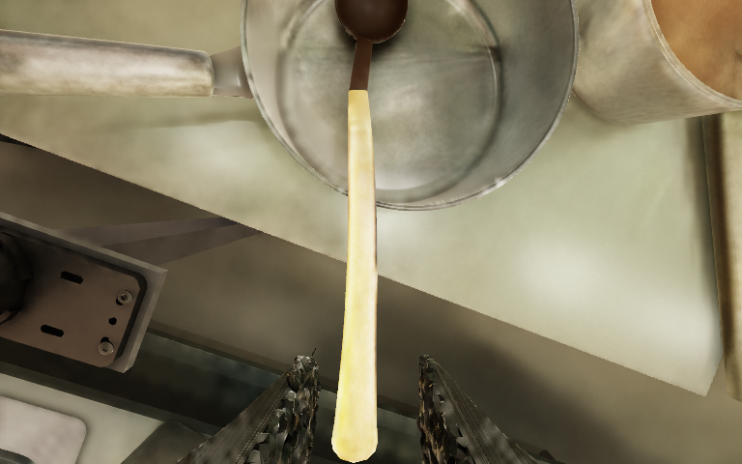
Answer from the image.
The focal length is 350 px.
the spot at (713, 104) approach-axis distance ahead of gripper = 5.9 inches.
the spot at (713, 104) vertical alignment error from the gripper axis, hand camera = Up 2.6 inches.
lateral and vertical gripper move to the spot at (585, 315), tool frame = Right 7.2 inches, down 4.2 inches.
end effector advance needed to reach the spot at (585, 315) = 7.2 inches.
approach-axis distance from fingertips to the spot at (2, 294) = 4.4 inches.
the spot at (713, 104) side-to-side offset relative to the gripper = Right 7.9 inches.
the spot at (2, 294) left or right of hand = Left.
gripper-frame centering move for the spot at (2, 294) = Left 9.3 inches, down 1.8 inches.
